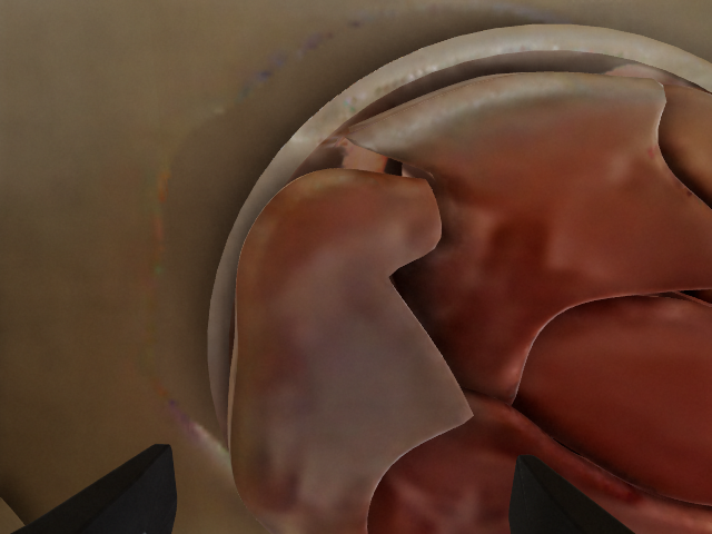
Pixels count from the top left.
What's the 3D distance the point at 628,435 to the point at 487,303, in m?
About 0.046 metres apart.
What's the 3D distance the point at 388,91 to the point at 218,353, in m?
About 0.069 metres apart.
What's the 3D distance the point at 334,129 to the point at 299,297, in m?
About 0.035 metres apart.
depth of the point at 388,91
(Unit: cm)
Estimated at 13.1 centimetres.
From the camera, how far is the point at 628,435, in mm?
I'd say 147 millimetres.
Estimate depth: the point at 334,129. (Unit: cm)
It's 13.3 centimetres away.
